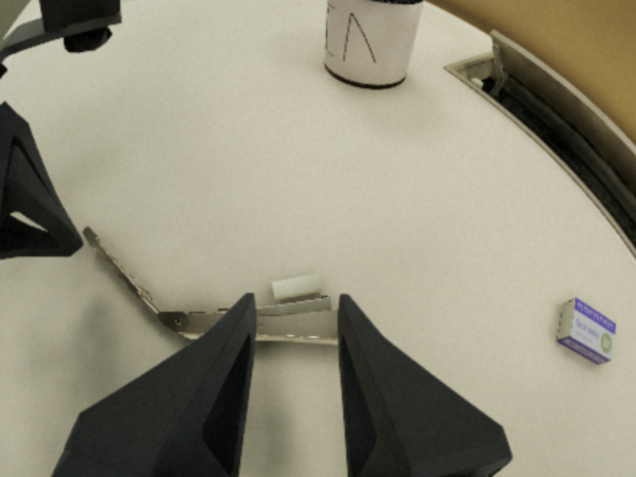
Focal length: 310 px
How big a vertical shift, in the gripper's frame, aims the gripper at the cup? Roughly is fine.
Up by 12cm
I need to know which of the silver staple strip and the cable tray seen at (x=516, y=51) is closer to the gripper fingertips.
The silver staple strip
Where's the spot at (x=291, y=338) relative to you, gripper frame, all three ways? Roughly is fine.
Left by 0cm / down by 4cm / forward by 1cm
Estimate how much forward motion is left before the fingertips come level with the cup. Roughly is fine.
17cm
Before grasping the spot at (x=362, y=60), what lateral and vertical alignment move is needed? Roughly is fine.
Right by 5cm / up by 9cm
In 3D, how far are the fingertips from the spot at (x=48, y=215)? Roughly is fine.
11cm
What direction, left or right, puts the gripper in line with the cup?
Right
